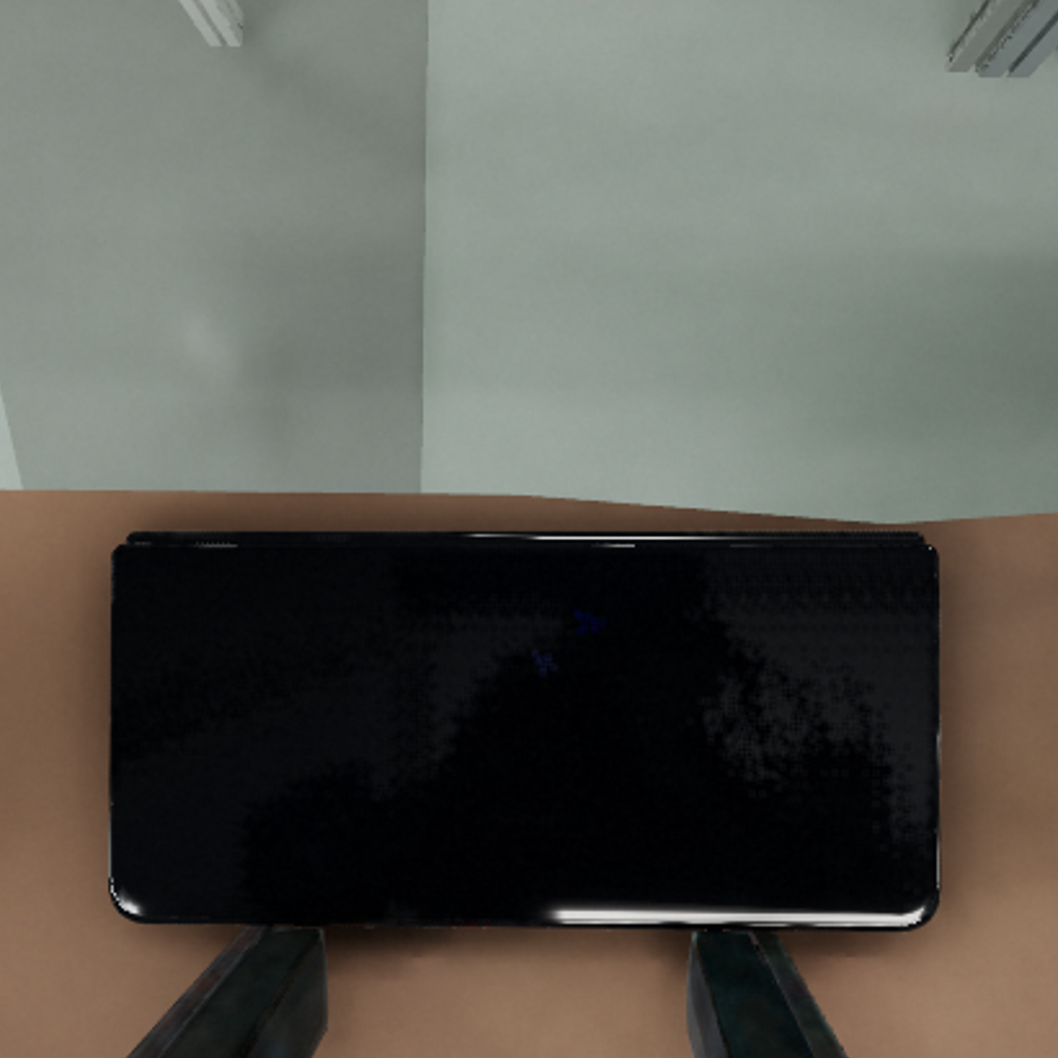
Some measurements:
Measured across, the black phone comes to 74 mm.
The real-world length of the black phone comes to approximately 155 mm.
